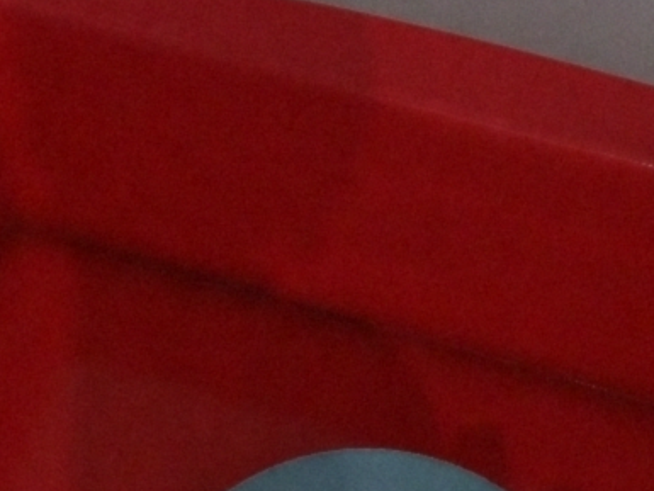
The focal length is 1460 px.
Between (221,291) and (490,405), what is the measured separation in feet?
0.165

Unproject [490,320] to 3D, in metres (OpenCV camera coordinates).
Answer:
(0.026, 0.012, 0.236)

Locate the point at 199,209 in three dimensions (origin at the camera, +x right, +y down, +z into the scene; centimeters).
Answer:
(-2.1, -0.6, 23.5)

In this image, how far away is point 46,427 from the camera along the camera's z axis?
242 millimetres

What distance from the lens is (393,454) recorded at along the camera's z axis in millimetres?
153

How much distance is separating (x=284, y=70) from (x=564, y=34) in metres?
0.067

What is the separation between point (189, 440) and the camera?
0.789 feet

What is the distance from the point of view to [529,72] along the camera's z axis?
196 mm

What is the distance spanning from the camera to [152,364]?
247mm

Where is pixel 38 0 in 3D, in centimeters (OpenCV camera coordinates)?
(-4.0, -3.3, 20.0)

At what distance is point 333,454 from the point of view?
152mm

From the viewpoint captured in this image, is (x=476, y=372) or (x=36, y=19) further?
(x=476, y=372)

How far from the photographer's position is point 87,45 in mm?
204

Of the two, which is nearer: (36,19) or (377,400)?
(36,19)

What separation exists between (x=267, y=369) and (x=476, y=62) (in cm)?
7.4

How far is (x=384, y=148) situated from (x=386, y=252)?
2.9cm

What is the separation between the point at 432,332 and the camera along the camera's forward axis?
24.6 centimetres

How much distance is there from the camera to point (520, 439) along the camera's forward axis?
24.0cm

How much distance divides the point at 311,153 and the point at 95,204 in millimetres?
51

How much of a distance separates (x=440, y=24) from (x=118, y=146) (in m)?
0.063
